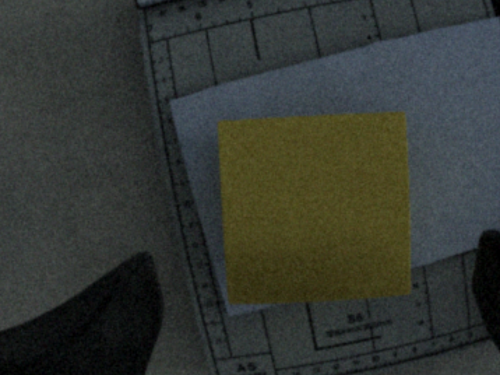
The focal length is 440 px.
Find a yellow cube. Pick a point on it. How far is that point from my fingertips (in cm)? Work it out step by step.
Where the fingertips would meet: pixel (317, 273), depth ≈ 12.3 cm
Yellow cube: pixel (354, 241), depth ≈ 13.5 cm
Forward = object depth − fingertip depth = 13.5 − 12.3 = 1.2 cm
Right of the fingertips ≈ 1.3 cm
Down from the fingertips ≈ -0.7 cm
Total distance = √(forward² + right² + down²) = √(1.2² + 1.3² + (-0.7)²) = 1.9 cm
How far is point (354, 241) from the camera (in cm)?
13.5
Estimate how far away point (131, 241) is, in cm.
23.7
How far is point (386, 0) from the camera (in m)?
0.197
